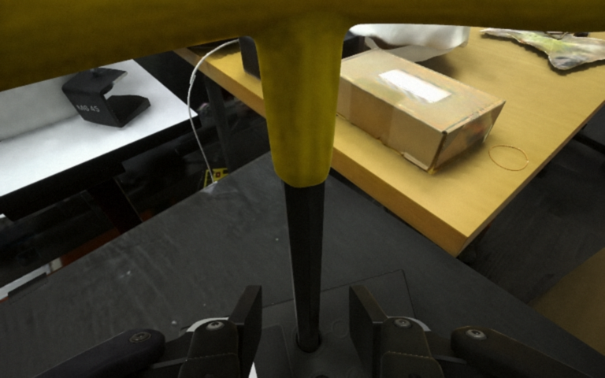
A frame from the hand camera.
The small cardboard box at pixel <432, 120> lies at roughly 24.5 centimetres from the camera.
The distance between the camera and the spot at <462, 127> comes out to 24.3 centimetres.
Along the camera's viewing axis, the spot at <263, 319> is 15.7 centimetres out.
